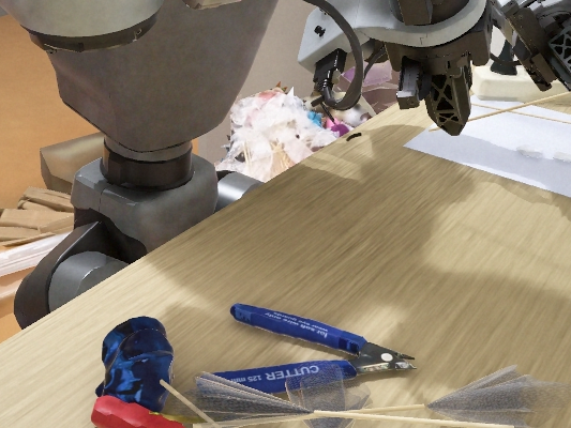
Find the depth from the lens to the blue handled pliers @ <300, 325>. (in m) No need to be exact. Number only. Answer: 0.49
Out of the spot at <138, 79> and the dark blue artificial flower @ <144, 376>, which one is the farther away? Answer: spot at <138, 79>
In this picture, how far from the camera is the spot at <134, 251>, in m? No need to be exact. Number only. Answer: 0.69
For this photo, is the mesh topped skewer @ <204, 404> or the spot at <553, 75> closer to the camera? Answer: mesh topped skewer @ <204, 404>
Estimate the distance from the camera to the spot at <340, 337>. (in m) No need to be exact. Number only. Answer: 0.48
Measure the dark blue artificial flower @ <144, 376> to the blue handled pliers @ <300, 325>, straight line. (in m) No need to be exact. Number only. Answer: 0.12
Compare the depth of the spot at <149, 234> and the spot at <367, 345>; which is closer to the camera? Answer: spot at <367, 345>
